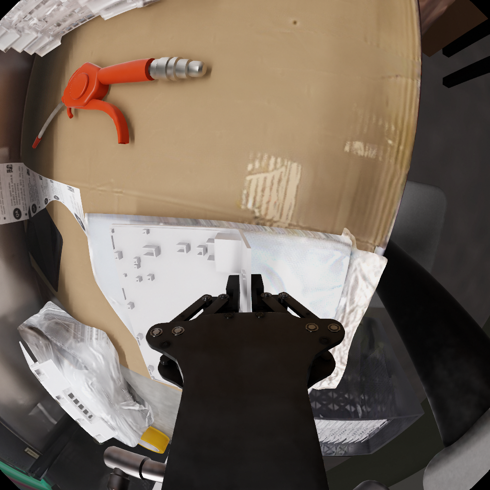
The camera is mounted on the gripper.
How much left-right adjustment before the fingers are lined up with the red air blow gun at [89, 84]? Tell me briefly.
169 millimetres left, approximately.
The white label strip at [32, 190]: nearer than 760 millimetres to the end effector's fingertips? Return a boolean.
true
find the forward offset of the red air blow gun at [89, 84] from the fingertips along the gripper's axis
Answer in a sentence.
The red air blow gun at [89, 84] is 68 millimetres ahead.
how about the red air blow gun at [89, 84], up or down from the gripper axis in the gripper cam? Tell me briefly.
Up from the camera's view.
